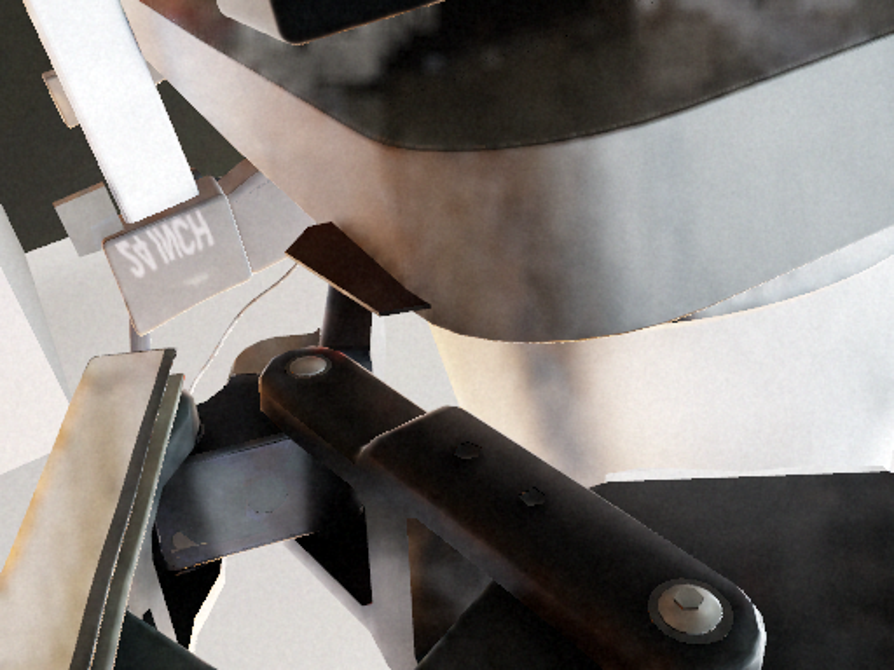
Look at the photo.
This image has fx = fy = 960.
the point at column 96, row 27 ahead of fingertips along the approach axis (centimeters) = 4
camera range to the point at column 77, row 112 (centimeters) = 20
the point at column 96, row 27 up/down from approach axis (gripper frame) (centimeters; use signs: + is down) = -3
